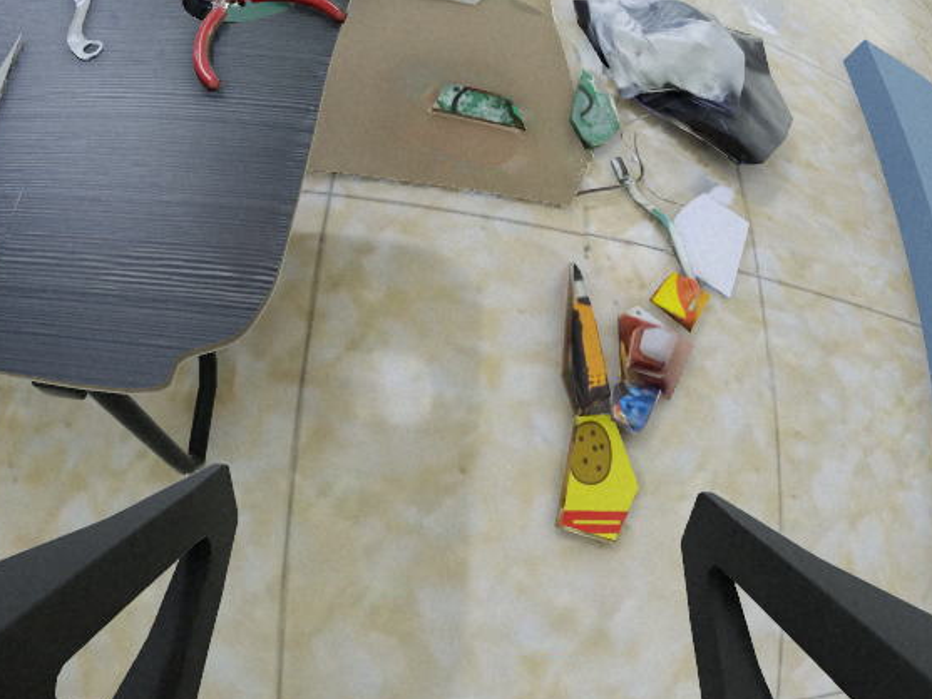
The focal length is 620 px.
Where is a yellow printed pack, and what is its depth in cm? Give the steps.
Location: (593, 443)
Opposite edges: (591, 538), (611, 421)
Span in pixels = sqrt((611 - 591)**2 + (538 - 421)**2) = 119 px
Real span ~ 10.8 cm
Depth = focal length * real span / span in pixels = 620 * 10.8 / 119 = 56.3 cm
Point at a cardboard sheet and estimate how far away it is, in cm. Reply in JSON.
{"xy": [373, 77], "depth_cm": 60.2}
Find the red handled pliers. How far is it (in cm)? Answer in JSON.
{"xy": [201, 54], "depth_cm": 27.4}
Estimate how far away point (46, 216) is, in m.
0.243
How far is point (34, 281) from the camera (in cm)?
23.5
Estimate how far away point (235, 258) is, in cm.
26.0
